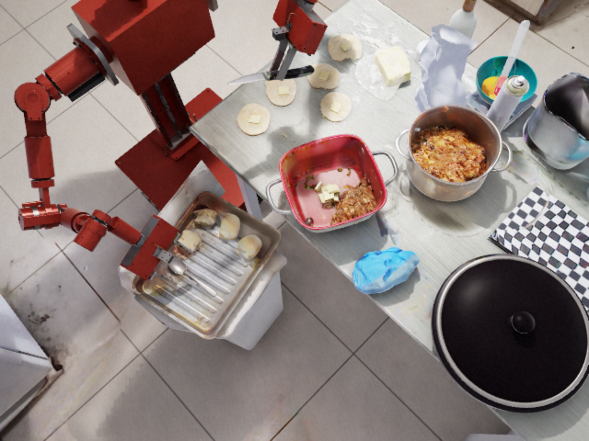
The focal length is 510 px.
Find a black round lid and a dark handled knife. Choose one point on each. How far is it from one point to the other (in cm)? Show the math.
Black round lid: pixel (505, 314), depth ≈ 116.7 cm
Dark handled knife: pixel (256, 78), depth ≈ 125.9 cm
Offset across the image ≈ 81.0 cm
Depth offset = 125.9 - 116.7 = 9.2 cm
Total distance = √(offset across the image² + depth offset²) = √(81.0² + 9.2²) = 81.5 cm
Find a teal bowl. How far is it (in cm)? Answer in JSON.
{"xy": [487, 82], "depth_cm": 147.5}
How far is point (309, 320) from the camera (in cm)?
223.8
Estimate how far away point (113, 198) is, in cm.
250.5
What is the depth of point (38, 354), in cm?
209.2
